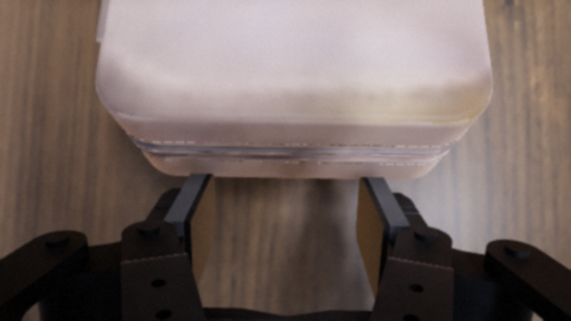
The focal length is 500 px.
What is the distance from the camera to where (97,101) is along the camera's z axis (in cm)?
20.6

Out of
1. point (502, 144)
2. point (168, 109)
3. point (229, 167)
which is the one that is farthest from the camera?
point (502, 144)

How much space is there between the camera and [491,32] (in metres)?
0.207

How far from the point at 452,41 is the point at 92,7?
15.4cm

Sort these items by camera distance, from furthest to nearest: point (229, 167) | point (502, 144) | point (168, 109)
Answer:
point (502, 144) > point (229, 167) > point (168, 109)

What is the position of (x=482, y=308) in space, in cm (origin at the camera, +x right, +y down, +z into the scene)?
(4.2, 3.2, 10.8)

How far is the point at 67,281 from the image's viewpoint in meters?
0.104

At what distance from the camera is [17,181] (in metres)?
0.203

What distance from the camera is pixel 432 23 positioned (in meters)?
0.125

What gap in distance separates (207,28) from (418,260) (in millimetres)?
74

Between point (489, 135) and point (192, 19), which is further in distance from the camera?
point (489, 135)

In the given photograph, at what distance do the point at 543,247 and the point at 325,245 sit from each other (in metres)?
0.086

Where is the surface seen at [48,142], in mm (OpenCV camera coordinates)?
(-97, -8, 205)

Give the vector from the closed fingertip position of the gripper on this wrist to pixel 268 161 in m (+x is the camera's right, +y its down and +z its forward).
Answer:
(-0.005, -0.015, -0.007)

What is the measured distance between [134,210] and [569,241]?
174 mm

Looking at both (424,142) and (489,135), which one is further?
(489,135)

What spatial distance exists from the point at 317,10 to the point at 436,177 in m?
0.103

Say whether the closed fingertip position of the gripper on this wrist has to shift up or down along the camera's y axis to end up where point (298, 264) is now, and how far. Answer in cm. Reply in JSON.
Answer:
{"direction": "down", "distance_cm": 2.6}

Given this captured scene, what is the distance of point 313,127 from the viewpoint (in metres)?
0.122

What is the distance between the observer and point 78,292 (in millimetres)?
106

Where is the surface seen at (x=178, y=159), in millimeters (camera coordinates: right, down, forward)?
(-31, 0, 148)

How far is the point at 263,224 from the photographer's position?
0.657 feet

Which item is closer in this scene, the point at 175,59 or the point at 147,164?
the point at 175,59

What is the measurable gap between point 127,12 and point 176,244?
0.202 ft

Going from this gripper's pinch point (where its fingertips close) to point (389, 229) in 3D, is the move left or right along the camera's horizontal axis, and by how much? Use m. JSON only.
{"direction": "right", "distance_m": 0.025}

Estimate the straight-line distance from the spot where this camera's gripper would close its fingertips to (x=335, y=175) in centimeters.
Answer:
1.9

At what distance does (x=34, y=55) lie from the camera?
0.209 metres
